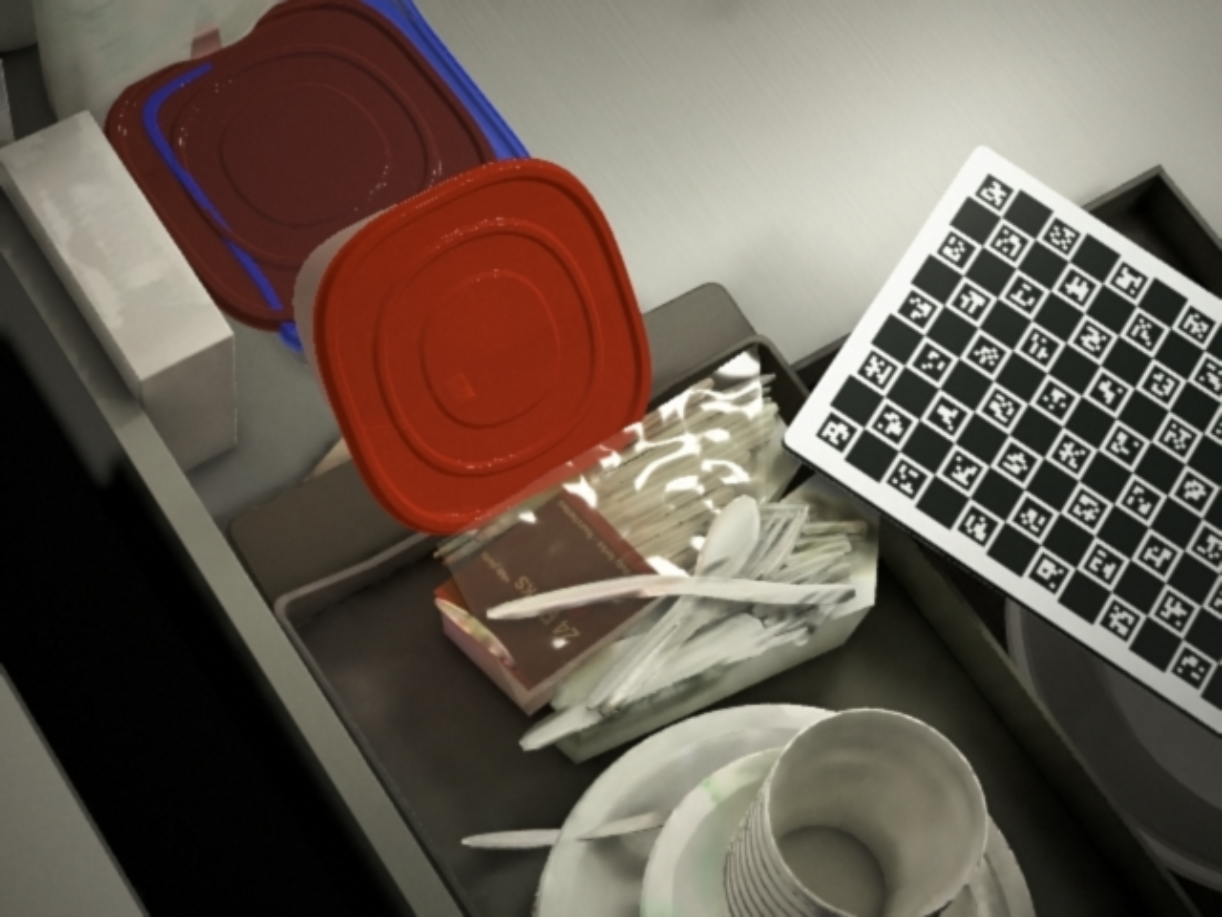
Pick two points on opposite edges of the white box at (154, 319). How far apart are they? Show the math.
Actual size ≈ 18.2 cm
Endpoints: (36, 132), (234, 445)
Apparent size = √((234 − 36)² + (445 − 132)²) = 370 px
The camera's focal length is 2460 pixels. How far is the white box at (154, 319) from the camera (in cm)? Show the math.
Distance from the camera = focal length × actual size / apparent size = 2460 × 18.2 / 370 = 121.0 cm
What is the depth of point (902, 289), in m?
1.203
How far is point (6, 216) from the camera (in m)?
1.179
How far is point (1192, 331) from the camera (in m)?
1.223
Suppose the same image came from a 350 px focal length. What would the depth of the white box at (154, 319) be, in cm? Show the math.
Distance from the camera = focal length × actual size / apparent size = 350 × 18.2 / 370 = 17.2 cm
